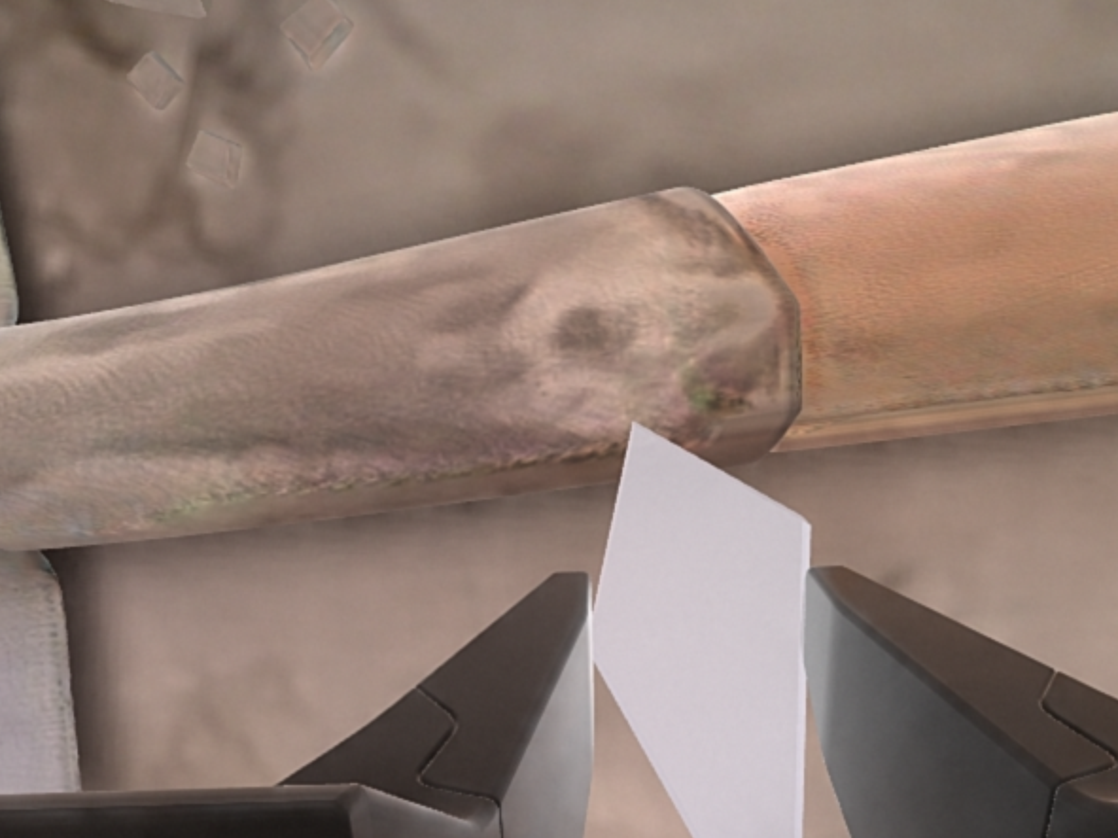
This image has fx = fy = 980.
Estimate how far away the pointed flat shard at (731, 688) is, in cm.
10.9
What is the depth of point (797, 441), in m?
0.143
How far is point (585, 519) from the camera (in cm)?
17.6
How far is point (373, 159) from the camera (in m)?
0.173
